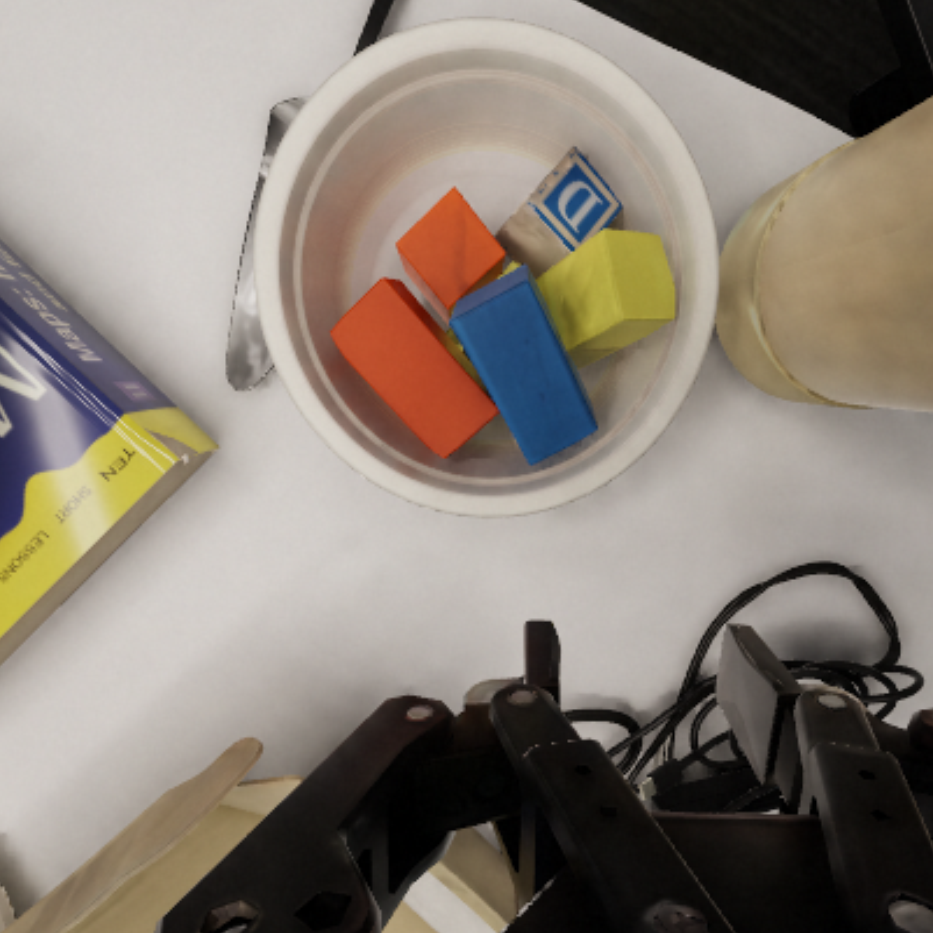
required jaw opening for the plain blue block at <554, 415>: 0.03 meters
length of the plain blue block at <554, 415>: 0.06 meters
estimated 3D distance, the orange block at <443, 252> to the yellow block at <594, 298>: 0.06 meters
